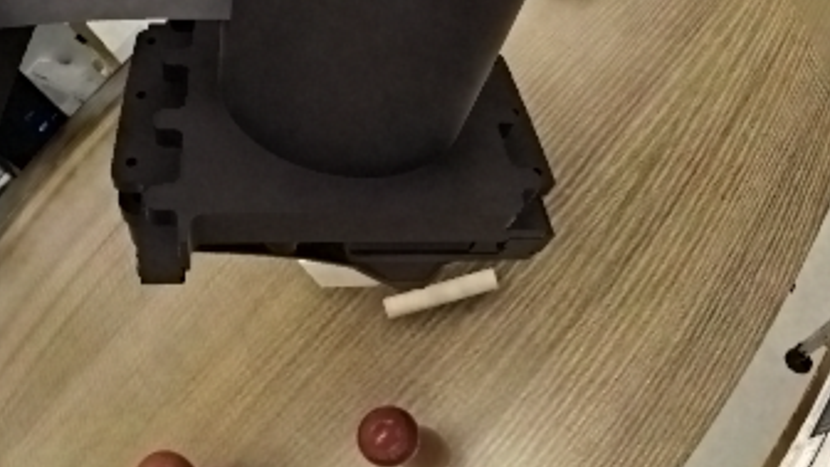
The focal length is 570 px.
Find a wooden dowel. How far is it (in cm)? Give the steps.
Pixel: (406, 300)
Opposite edges: (385, 309), (496, 277)
Apparent span = sqrt((496 - 385)^2 + (309 - 277)^2) = 116 px
Physical span: about 4.8 cm
Depth = focal length * physical span / apparent span = 570 * 4.8 / 116 = 23.6 cm
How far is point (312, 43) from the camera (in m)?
0.083
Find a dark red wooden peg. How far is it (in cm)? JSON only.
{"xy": [384, 441], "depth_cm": 15.2}
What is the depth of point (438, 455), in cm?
19.0
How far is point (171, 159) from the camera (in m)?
0.110
